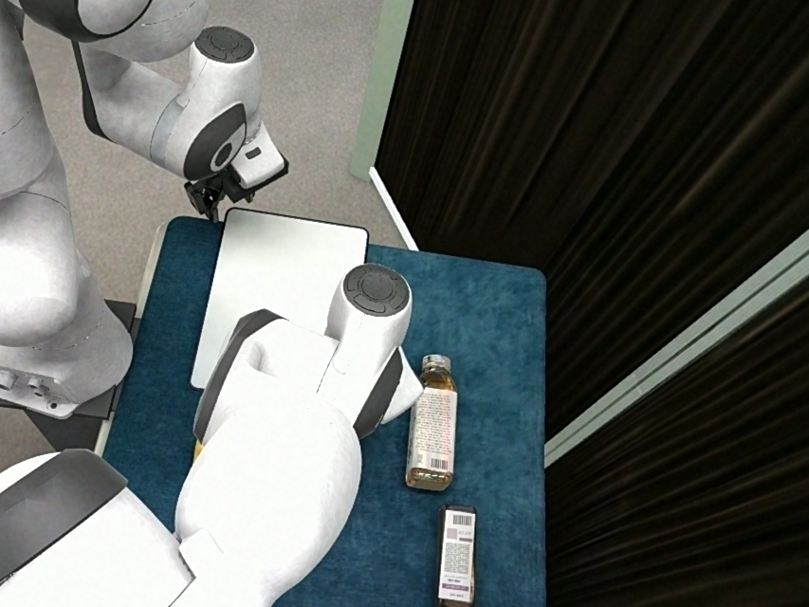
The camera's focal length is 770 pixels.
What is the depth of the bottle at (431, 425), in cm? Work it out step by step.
True size ≈ 16.9 cm
Opposite edges: (428, 489), (435, 367)
Apparent size = √((435 - 428)² + (489 - 367)²) = 122 px
Distance from the camera = focal length · true size / apparent size = 770 · 16.9 / 122 = 106.7 cm
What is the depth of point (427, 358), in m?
1.099
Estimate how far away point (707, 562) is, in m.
0.900
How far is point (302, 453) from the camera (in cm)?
47.7
